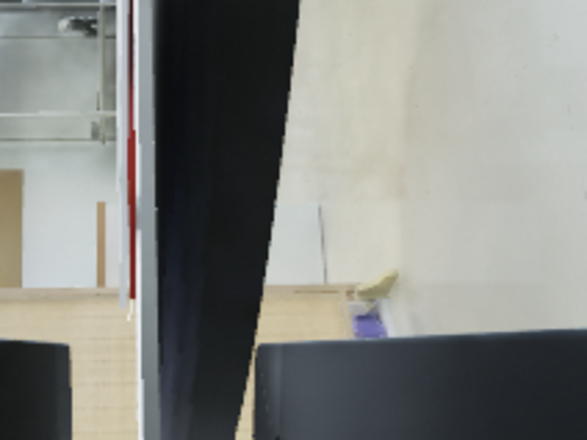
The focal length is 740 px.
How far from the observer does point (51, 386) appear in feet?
0.225

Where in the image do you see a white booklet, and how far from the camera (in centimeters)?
(145,253), 9.0 centimeters

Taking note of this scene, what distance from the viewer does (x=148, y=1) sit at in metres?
0.103

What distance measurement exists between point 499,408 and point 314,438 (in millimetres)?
31

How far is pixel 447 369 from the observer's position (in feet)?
0.137

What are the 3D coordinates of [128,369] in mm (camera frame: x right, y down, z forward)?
(-444, 404, 1958)

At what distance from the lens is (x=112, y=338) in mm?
1990

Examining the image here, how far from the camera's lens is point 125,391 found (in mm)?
1927

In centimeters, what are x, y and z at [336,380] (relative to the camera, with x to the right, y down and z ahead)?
(0.3, 1.2, 5.9)

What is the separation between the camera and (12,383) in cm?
5.2

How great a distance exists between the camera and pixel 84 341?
6.464ft

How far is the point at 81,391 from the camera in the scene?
190.2 cm
